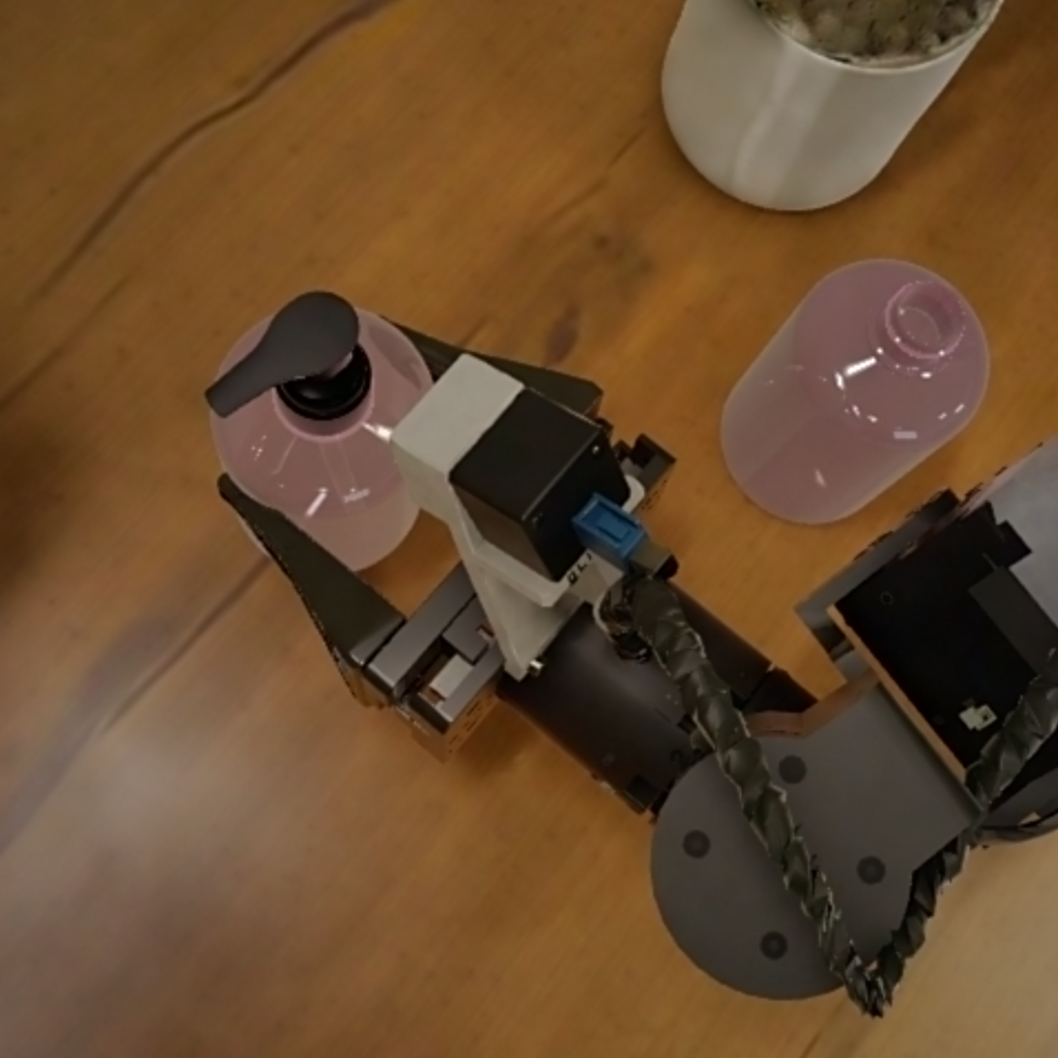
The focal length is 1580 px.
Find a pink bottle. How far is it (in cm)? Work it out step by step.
Position in the image: (868, 401)
Endpoints: (783, 324), (920, 461)
Apparent span = √((920 − 783)² + (461 − 324)²) = 194 px
Actual span ≈ 6.1 cm
Depth = focal length × actual span ÷ apparent span = 1580 × 6.1 ÷ 194 = 49.7 cm
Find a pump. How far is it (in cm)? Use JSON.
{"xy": [324, 379], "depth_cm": 41.2}
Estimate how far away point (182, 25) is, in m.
0.600
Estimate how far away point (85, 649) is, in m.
0.522
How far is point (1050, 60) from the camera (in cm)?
66.1
